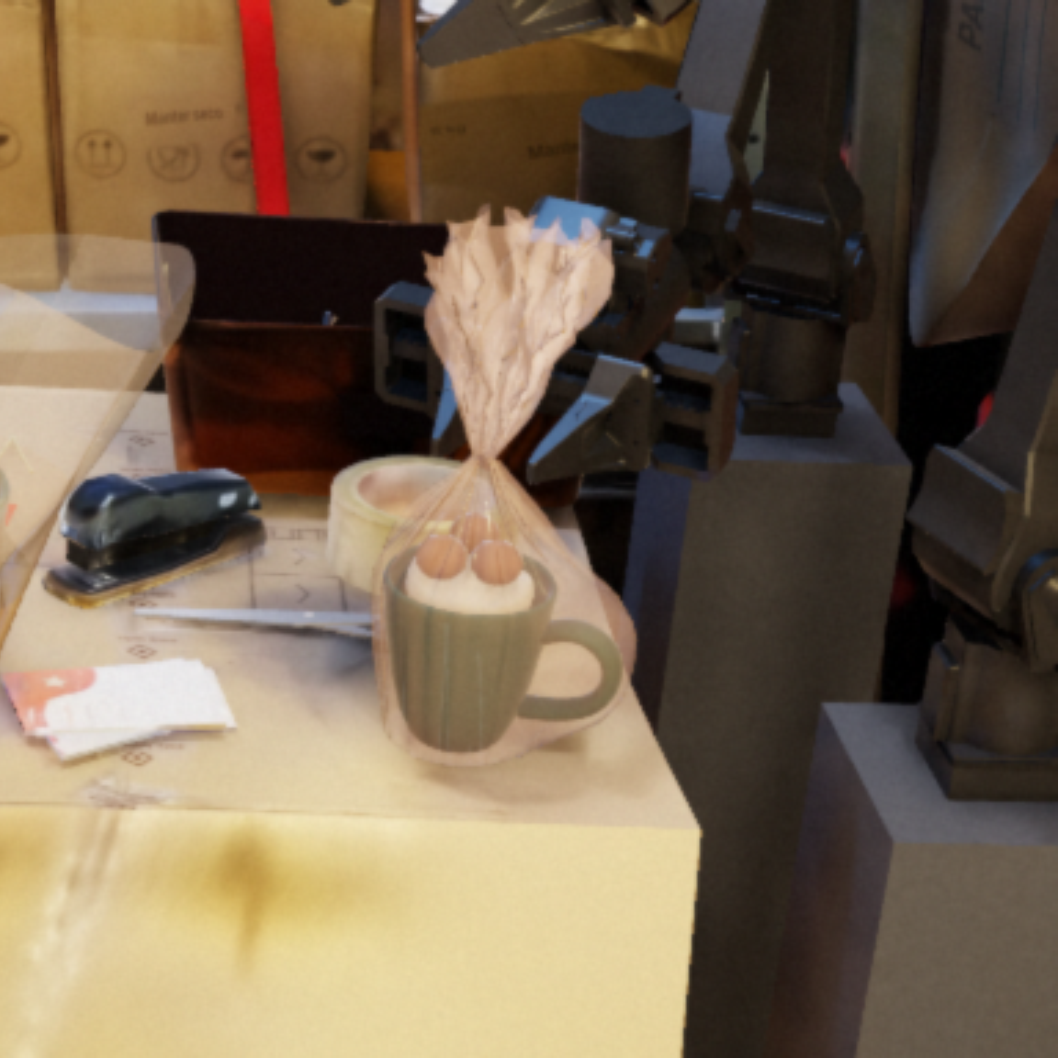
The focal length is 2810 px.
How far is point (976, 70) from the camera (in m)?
1.93
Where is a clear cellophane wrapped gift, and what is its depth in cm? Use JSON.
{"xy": [486, 637], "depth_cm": 131.6}
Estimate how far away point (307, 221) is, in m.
1.76
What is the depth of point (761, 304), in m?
1.77
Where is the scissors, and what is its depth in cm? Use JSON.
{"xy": [345, 624], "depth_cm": 148.0}
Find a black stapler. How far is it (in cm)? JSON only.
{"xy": [172, 516], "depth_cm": 151.4}
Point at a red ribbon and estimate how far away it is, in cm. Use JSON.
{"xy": [257, 89], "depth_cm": 203.7}
